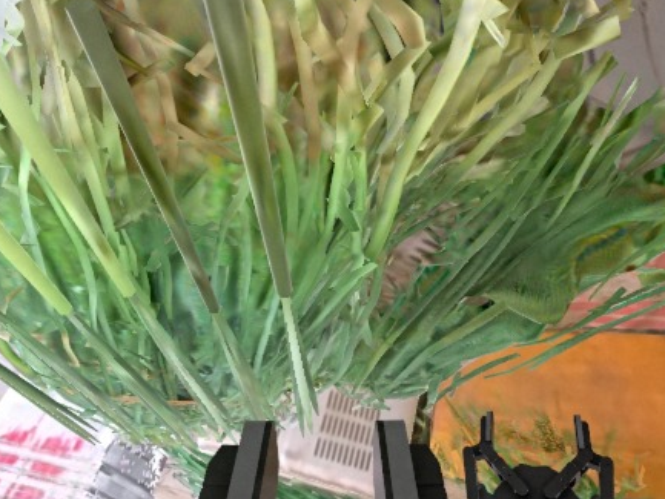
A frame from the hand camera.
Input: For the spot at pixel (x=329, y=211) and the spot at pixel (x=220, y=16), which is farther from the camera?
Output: It would be the spot at pixel (x=329, y=211).
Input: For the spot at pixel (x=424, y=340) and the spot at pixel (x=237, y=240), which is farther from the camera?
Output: It would be the spot at pixel (x=424, y=340).
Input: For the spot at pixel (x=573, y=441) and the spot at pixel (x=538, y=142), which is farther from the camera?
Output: It would be the spot at pixel (x=573, y=441).
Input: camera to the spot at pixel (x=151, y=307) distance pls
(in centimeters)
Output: Its depth is about 23.5 centimetres.
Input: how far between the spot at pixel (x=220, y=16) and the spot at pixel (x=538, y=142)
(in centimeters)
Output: 18.0 centimetres or so.
